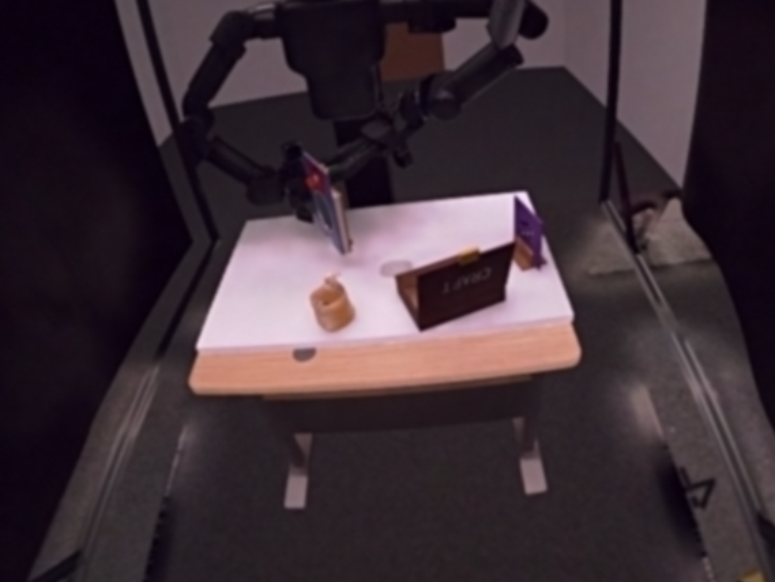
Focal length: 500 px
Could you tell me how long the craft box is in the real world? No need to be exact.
Around 0.23 meters long.
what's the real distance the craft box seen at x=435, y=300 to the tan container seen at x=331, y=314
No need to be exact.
Looks like 0.21 meters.
